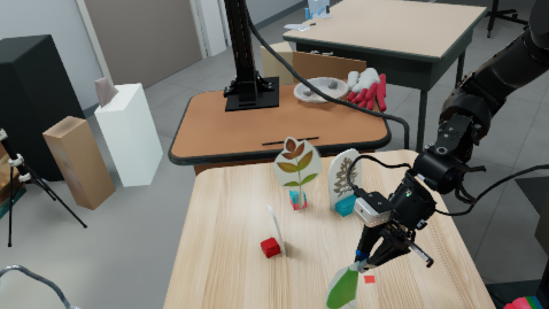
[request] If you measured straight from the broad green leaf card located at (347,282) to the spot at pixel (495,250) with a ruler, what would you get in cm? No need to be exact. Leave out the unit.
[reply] 138
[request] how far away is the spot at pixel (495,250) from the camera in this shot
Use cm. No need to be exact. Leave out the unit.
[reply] 178
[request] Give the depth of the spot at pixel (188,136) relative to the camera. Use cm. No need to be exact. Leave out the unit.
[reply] 135
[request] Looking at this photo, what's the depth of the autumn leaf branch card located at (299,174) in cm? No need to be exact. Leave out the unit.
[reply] 96
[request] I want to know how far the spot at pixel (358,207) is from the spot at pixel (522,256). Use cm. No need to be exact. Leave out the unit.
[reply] 149
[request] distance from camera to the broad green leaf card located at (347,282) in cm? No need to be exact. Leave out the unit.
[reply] 69
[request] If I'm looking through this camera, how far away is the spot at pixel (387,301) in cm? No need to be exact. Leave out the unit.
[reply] 78
